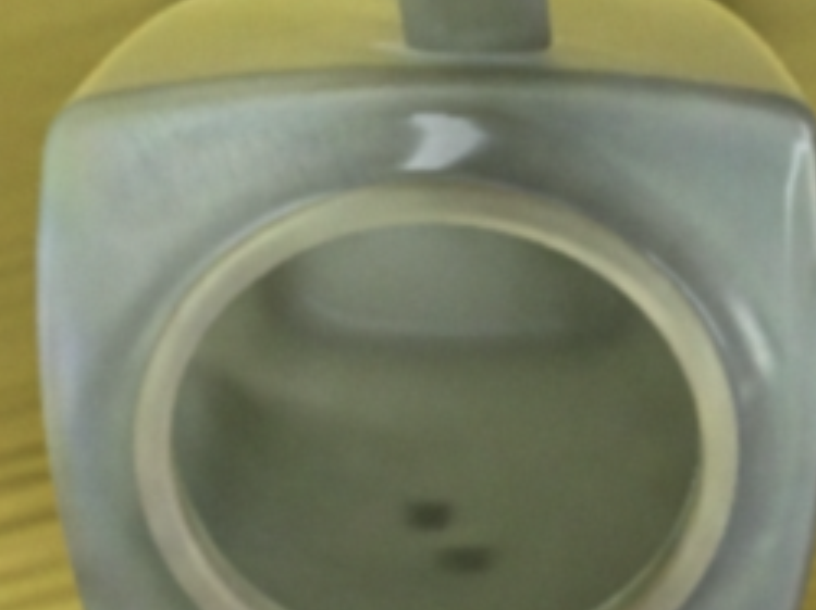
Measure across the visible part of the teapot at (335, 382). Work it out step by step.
Actual size ≈ 7.3 cm
Opposite edges: (78, 594), (757, 35)
Size in pixels = √((757 - 78)² + (594 - 35)²) = 880 px
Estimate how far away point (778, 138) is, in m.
0.145
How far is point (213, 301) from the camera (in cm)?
14.8
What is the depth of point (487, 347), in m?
0.220
